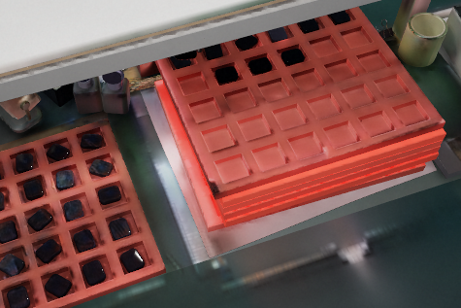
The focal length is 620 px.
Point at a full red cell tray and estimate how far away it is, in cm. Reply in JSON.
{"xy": [106, 251], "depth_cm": 110.3}
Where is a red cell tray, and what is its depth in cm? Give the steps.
Location: (345, 96)
Endpoints: (185, 130), (400, 62)
Apparent size = sqrt((400 - 185)**2 + (130 - 62)**2) = 225 px
True size ~ 44.5 cm
Depth = focal length * true size / apparent size = 620 * 44.5 / 225 = 122.6 cm
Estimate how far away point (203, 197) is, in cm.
115.8
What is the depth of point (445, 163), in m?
1.184
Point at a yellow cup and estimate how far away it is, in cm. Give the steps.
Location: (422, 25)
Endpoints: (412, 66), (432, 13)
Apparent size = sqrt((432 - 412)**2 + (66 - 13)**2) = 57 px
True size ~ 11.7 cm
Depth = focal length * true size / apparent size = 620 * 11.7 / 57 = 127.3 cm
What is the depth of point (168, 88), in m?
1.193
